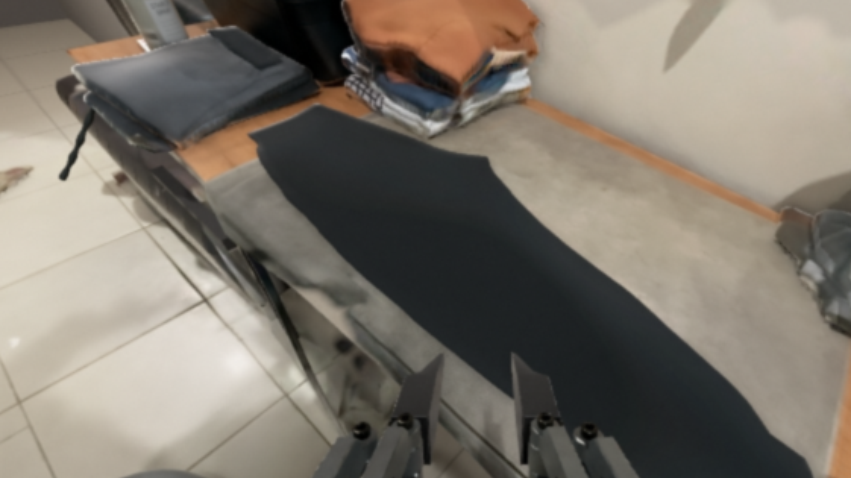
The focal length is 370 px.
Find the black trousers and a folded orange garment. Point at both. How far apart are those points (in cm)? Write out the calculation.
Black trousers: at (613, 367), depth ~ 31.0 cm
Folded orange garment: at (381, 25), depth ~ 44.7 cm
Gap in the image plane ~ 44.5 cm
Depth gap = 44.7 - 31.0 = 13.7 cm
Straight-line distance = sqrt(gap in the image plane**2 + depth gap**2) = sqrt(44.5**2 + 13.7**2) = 46.6 cm
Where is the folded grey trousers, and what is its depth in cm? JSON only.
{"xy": [219, 62], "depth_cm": 49.6}
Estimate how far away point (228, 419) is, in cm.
112.2
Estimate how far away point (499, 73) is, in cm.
52.7
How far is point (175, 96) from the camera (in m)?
0.452
